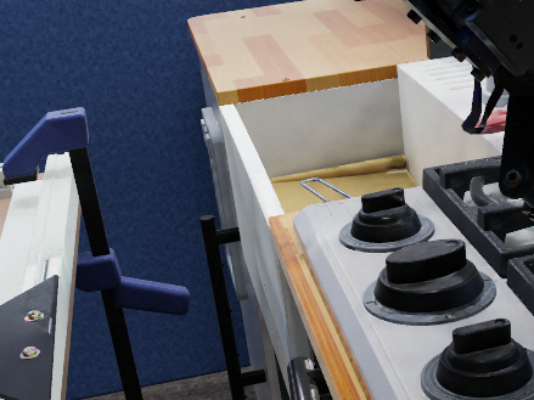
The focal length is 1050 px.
Question: Width across the stove knob at (479,354), please. I need it in centimeters.
Answer: 3.4 centimetres.

Question: What's the range from the camera to the stove knob at (479,354)? I need it in centimeters.
Answer: 38.5 centimetres.

